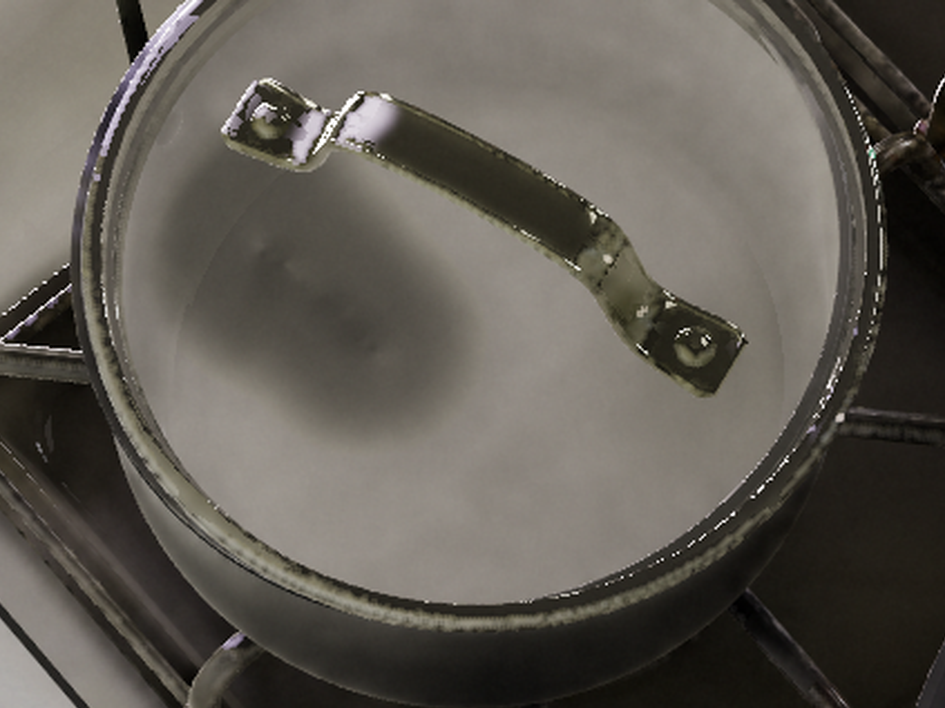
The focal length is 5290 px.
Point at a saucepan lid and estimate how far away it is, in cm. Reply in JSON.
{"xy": [423, 327], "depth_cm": 109.9}
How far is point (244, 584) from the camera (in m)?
1.118
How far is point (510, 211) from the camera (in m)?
1.071
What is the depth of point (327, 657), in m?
1.137
